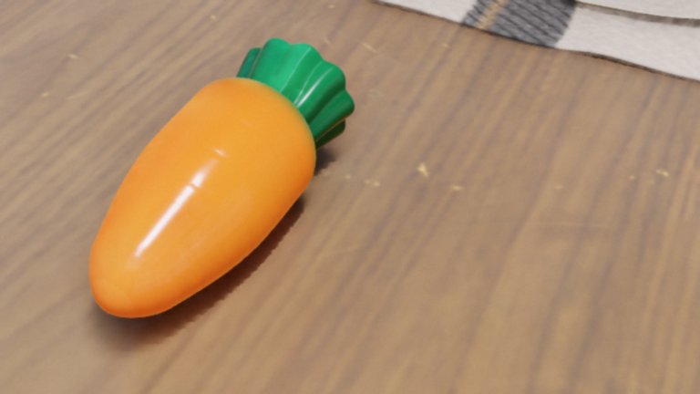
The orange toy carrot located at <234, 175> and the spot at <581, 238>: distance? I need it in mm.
101 millimetres

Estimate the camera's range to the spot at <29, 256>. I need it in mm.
221 millimetres

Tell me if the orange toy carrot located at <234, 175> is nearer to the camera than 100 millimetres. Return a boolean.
false

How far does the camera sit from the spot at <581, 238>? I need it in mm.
233 millimetres

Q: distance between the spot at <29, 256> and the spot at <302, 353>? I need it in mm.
79 millimetres

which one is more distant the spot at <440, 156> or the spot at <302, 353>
the spot at <440, 156>

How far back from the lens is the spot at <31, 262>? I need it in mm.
219 millimetres

